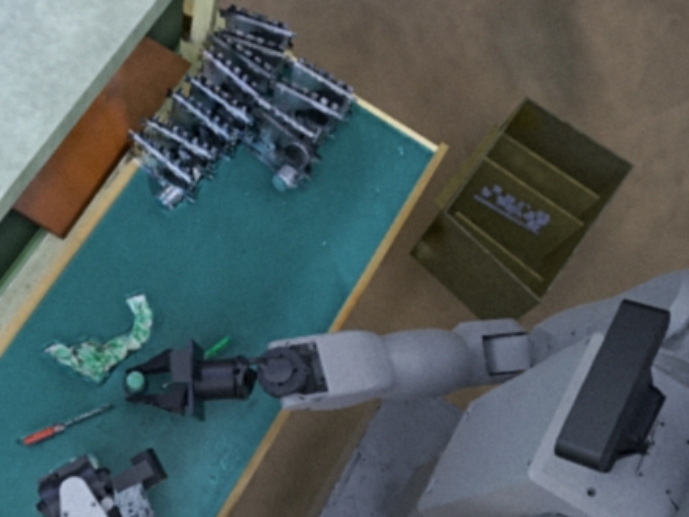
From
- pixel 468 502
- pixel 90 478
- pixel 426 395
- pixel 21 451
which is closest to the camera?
pixel 90 478

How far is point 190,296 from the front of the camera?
1424 millimetres

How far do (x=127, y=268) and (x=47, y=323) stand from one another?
5.48 inches

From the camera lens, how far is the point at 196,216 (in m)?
1.467

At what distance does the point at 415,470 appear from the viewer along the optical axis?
1815mm

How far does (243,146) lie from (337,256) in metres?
0.228

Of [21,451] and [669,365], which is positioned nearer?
[669,365]

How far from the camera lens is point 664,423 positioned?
100.7cm

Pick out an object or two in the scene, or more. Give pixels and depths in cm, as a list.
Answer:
- metal mechanism [271,146]: 149.3 cm
- green patterned cloth [96,361]: 134.6 cm

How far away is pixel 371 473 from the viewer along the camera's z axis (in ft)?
6.220

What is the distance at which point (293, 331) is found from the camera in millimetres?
1440

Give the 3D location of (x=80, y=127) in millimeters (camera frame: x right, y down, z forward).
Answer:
(-401, -198, 1471)

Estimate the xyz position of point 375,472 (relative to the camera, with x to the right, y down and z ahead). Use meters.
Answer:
(0.060, 0.424, 1.898)

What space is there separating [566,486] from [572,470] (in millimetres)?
18

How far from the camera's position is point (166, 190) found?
4.697 ft

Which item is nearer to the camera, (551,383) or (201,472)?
(551,383)

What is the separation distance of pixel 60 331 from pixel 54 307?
0.119 ft

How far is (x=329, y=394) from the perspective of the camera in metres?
1.293
